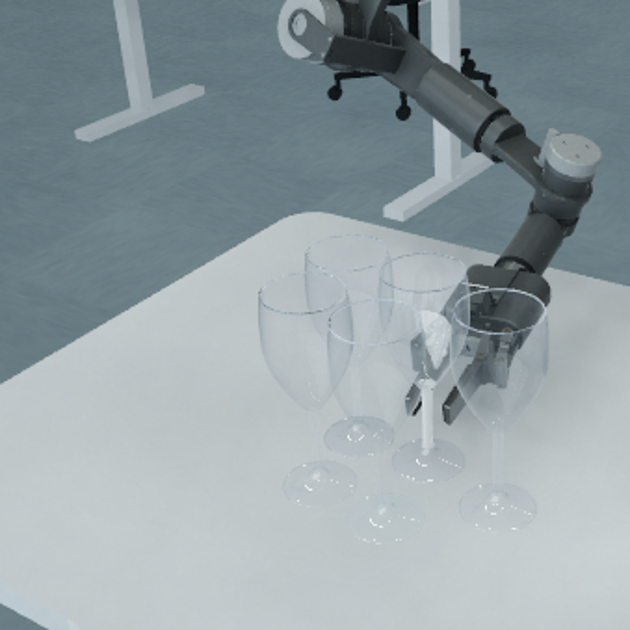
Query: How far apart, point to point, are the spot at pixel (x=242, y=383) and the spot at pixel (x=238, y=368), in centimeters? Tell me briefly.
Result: Best guess: 3.0 cm.
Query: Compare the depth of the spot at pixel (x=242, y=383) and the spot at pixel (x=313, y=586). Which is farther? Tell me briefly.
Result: Looks like the spot at pixel (x=242, y=383).
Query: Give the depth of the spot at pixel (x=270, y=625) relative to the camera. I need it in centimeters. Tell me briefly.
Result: Depth: 86.6 cm.
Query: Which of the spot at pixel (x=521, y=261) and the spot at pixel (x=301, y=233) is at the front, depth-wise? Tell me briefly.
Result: Closer: the spot at pixel (x=521, y=261)
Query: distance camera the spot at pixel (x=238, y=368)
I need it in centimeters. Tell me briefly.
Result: Approximately 119.9 cm.
